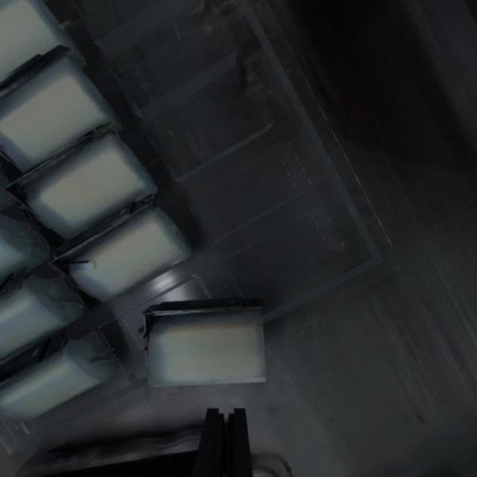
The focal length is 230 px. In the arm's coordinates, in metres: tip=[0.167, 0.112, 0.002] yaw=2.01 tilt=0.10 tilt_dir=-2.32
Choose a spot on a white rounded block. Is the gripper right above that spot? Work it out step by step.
White rounded block: at (204, 350)
Spot straight below the gripper: (232, 363)
Offset right in the image: about -0.015 m
Offset up in the image: about 0.007 m
Image right, in the arm's axes = (cos(yaw), sin(yaw)) = (cos(2.01), sin(2.01)) = (-0.425, 0.905)
Image up, in the arm's axes = (-sin(yaw), cos(yaw)) = (-0.905, -0.425)
Move = offset right * image right + offset up * image up = -0.015 * (-0.425, 0.905) + 0.007 * (-0.905, -0.425) = (0.000, -0.017) m
New position = tip + move = (0.167, 0.112) + (0.000, -0.017) = (0.167, 0.095) m
Distance to move = sqrt(0.000^2 + (-0.017)^2) = 0.017 m
Lined up (within 0.02 m)? 0.017 < 0.02, so yes
